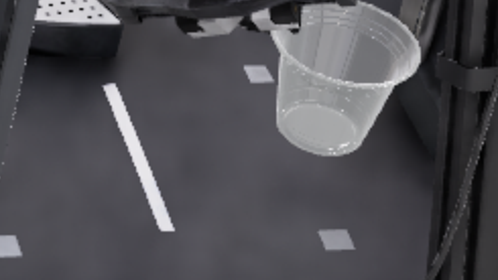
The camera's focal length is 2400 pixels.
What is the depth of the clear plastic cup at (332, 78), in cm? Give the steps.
Actual size: about 8.4 cm
Endpoints: (278, 82), (412, 73)
Apparent size = sqrt((412 - 278)^2 + (82 - 73)^2) = 134 px
Depth = focal length * actual size / apparent size = 2400 * 8.4 / 134 = 150.4 cm
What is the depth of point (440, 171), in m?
1.043
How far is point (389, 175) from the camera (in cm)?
156.3
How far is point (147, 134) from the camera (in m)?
1.555
